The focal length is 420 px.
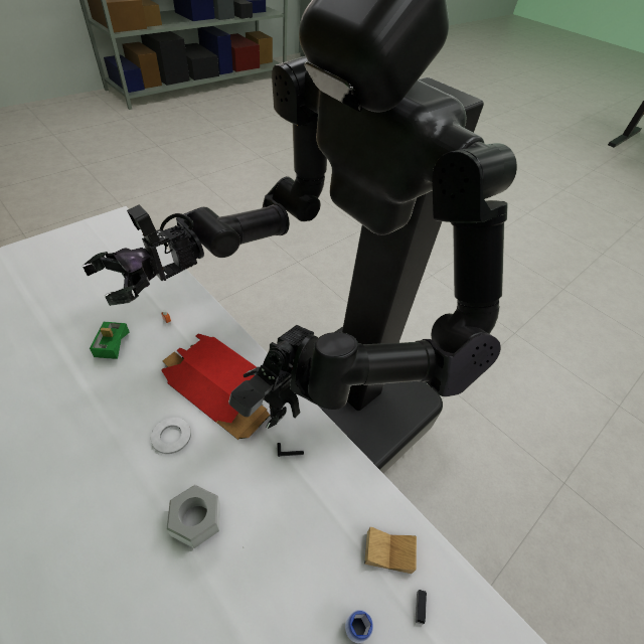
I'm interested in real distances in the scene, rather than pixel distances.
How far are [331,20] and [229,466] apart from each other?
0.81 meters

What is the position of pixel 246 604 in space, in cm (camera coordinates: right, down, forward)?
(-13.0, 48.2, 71.3)

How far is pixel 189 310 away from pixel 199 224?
0.27m

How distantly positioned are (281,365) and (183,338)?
43.9 centimetres

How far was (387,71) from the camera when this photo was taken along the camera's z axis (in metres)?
0.61

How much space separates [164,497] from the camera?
816 mm

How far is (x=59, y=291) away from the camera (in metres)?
1.15

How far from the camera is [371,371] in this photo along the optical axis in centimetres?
73.7

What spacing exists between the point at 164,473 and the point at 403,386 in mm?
1106

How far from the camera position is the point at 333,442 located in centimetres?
92.3

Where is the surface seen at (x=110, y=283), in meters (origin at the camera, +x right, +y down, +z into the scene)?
(-0.601, -0.110, 1.186)

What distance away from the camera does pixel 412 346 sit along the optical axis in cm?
77.4

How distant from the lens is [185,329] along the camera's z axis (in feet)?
3.60

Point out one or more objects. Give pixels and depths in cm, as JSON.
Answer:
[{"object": "gray hex nut", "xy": [212, 506], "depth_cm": 76.5}, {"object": "washer", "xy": [176, 421], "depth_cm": 91.7}, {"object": "blue cylinder", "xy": [366, 620], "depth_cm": 68.4}, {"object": "green notched block", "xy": [103, 339], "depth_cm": 101.1}, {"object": "wooden v-notched block", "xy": [384, 546], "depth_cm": 77.8}]

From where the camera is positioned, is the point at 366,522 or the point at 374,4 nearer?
the point at 374,4

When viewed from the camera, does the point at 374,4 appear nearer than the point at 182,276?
Yes

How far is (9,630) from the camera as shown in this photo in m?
0.66

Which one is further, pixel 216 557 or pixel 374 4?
pixel 216 557
